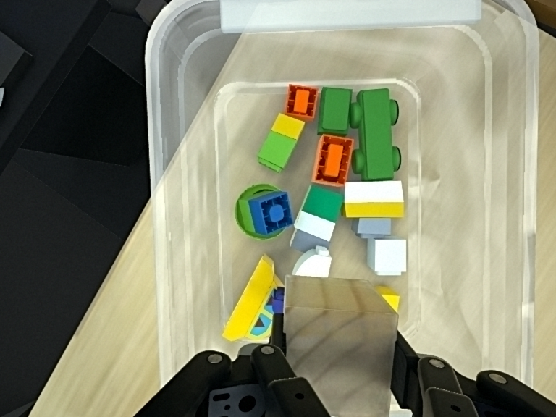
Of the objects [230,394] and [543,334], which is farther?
[543,334]

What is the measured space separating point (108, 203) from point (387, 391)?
1153 mm

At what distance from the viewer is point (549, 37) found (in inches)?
13.28

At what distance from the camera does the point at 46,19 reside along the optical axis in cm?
33.9

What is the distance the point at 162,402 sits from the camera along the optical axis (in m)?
0.083

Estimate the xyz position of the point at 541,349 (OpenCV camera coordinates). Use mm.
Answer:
(310, 166, 356)

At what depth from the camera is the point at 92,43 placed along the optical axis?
1.050 metres

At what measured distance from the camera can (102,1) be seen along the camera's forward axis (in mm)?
343

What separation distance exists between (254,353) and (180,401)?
0.031 metres

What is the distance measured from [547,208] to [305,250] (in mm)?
286

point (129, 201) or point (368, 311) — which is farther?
point (129, 201)

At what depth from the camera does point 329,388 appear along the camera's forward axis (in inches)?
5.26

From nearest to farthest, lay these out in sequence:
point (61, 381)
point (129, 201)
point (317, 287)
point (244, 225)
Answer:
point (317, 287) → point (244, 225) → point (61, 381) → point (129, 201)

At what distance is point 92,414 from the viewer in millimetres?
372

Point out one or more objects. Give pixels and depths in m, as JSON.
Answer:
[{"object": "orange block", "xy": [327, 151], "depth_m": 0.310}, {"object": "green toy", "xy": [381, 167], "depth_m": 0.313}, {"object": "green brick", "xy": [330, 125], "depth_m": 0.321}, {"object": "yellow block", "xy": [259, 292], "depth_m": 0.325}, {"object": "small orange brick", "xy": [302, 96], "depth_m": 0.324}]

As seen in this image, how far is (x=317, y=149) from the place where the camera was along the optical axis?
341mm

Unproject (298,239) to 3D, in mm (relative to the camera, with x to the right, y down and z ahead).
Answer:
(22, 33, 321)

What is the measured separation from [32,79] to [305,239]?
0.356 metres
